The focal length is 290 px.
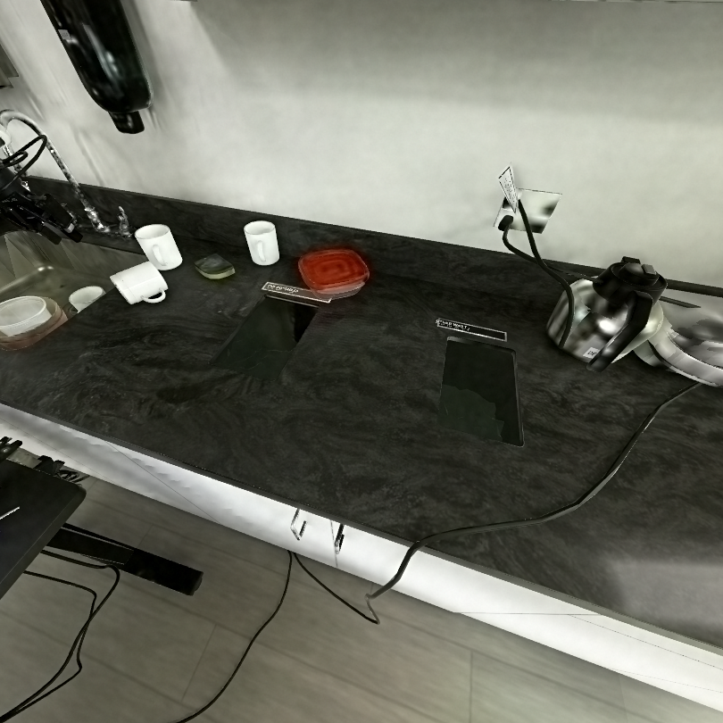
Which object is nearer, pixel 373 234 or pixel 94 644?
pixel 373 234

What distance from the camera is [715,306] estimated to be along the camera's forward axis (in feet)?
1.906

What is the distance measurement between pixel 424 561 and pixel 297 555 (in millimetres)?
754

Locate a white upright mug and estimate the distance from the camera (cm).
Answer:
(169,253), 72.4 cm

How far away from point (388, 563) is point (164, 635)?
86.4 cm

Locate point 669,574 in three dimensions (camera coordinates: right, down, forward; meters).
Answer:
(0.383, 0.266, 0.377)

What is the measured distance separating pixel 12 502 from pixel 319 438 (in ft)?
1.826

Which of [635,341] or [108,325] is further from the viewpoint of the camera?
[108,325]

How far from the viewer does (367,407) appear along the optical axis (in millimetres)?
510

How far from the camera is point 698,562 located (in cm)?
38.8

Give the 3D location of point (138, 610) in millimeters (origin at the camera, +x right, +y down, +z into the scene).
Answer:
(-755, 834, 944)

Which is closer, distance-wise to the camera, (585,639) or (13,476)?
(13,476)

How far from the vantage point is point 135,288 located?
2.042ft

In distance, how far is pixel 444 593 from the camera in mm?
729

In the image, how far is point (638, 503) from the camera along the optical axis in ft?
1.415

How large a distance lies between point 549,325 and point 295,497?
0.616 m

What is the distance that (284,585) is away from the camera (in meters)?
1.015

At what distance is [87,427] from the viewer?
45.4 cm
